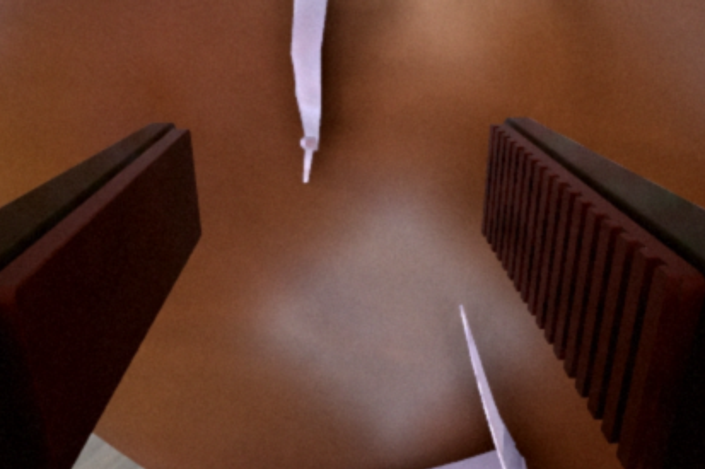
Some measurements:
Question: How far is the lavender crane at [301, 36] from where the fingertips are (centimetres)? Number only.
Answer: 5.3

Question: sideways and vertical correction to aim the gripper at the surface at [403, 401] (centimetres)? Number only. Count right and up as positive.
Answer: [2.2, -9.8]

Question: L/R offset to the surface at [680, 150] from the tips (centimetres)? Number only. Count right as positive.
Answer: 9.6

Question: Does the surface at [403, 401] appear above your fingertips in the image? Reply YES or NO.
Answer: NO

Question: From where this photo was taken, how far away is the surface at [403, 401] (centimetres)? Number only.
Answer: 22.1

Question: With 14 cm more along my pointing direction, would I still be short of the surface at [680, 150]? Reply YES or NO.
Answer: NO

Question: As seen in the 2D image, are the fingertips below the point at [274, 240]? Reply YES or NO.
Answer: NO

